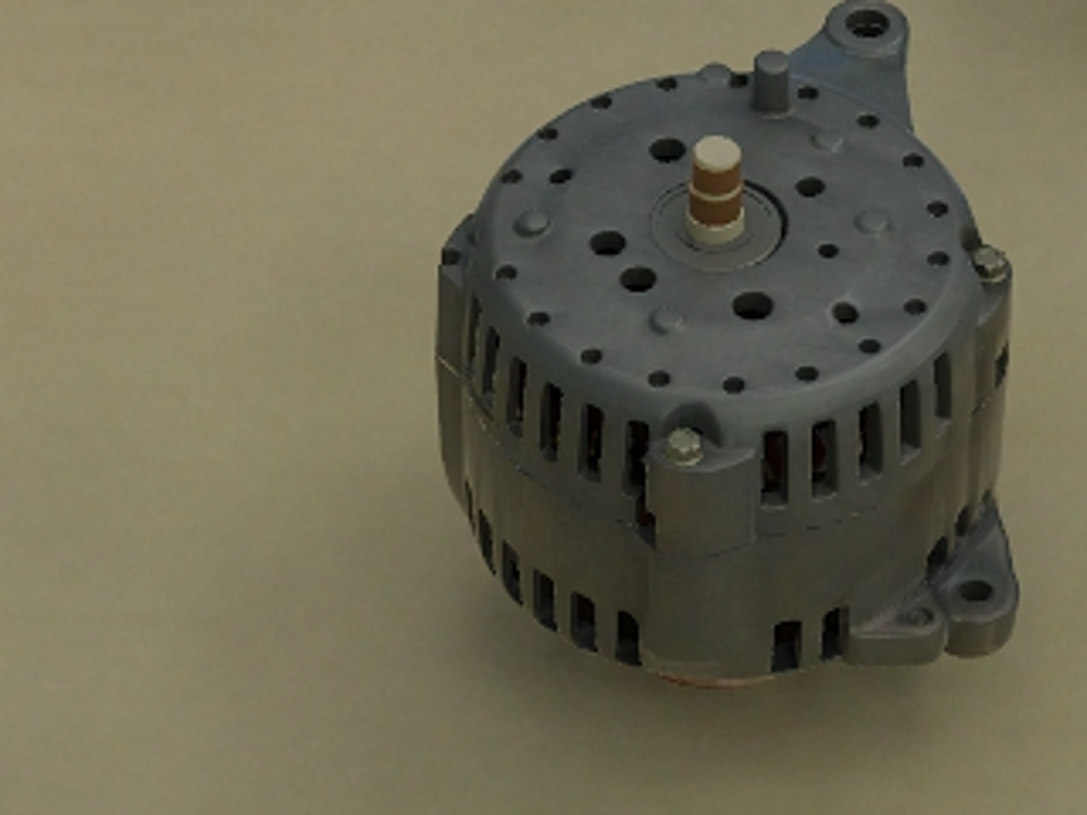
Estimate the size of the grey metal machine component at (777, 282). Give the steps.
True size ≈ 13.5 cm
Edges: (476, 410), (967, 202)
Apparent size = √((967 − 476)² + (410 − 202)²) = 533 px
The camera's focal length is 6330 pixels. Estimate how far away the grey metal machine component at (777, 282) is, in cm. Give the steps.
Distance from the camera = focal length × true size / apparent size = 6330 × 13.5 / 533 = 160.3 cm
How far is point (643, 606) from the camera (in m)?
1.595
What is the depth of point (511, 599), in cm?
169.9
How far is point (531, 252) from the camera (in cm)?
159.5
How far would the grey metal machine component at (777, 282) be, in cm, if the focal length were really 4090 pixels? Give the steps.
Distance from the camera = focal length × true size / apparent size = 4090 × 13.5 / 533 = 103.6 cm
